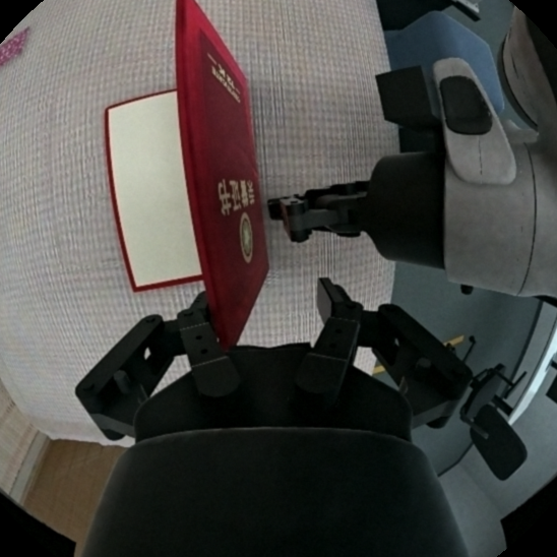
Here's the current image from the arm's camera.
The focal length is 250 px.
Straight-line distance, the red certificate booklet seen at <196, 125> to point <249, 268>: 11 centimeters.
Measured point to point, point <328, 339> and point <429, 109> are 11 centimeters apart.
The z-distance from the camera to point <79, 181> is 20 centimeters.
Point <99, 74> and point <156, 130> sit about 12 centimeters from each other.
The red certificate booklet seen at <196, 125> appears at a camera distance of 10 centimeters.
